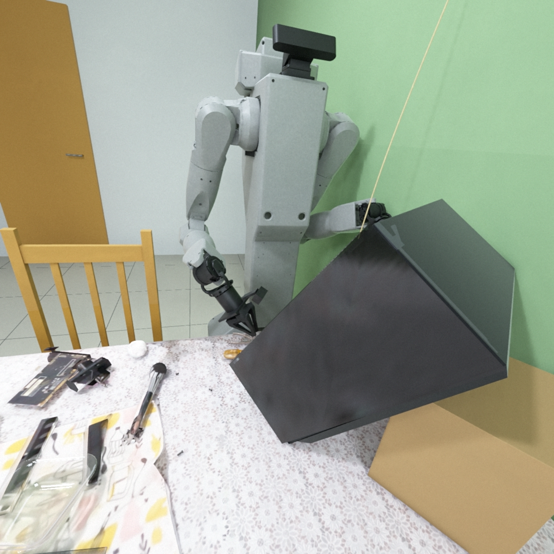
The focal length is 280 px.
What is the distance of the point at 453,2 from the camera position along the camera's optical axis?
66.2 centimetres

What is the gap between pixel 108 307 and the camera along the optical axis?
219.0 cm

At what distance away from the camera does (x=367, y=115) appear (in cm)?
99.8

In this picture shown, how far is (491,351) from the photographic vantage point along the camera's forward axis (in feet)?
0.940

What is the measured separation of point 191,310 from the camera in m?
2.264

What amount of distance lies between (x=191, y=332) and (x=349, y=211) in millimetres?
1512

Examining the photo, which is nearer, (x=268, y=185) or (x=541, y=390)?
(x=541, y=390)

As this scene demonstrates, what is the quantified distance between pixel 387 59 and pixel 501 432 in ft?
3.405

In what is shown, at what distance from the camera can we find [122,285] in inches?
41.19

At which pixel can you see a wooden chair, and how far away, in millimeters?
[35, 311], 997 millimeters

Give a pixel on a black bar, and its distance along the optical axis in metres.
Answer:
(37,442), 0.506 metres

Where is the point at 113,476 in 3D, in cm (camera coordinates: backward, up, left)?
(-47.6, -33.8, 27.7)

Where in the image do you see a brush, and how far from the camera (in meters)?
[156, 369], 0.660 meters

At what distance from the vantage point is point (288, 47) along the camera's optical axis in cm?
71.8

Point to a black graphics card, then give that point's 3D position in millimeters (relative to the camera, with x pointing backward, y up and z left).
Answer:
(39, 396), at (-583, -248, 494)

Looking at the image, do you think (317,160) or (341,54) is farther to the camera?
(341,54)

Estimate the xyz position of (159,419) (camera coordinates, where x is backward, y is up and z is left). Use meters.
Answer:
(-0.577, -0.293, 0.242)

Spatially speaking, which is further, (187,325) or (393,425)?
(187,325)

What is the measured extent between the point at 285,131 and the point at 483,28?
48.5 centimetres

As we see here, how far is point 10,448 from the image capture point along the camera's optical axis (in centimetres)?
50.1

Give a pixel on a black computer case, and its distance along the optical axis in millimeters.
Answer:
[420,267], 317 millimeters

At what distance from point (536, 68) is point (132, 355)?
1.034 meters
